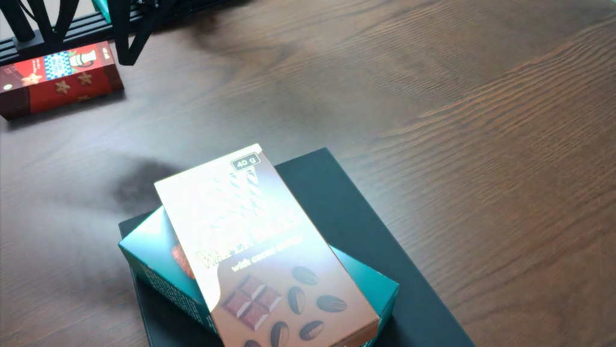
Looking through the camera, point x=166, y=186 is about 291 millimeters away.
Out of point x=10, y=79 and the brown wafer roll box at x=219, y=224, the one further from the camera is point x=10, y=79.
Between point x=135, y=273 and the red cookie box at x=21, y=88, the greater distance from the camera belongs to the red cookie box at x=21, y=88.
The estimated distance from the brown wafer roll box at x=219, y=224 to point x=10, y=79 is 439 millimeters.
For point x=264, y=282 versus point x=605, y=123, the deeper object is point x=605, y=123.
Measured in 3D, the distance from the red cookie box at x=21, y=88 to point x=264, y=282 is 461 millimeters.
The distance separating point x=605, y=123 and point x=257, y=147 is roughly 449 millimeters.
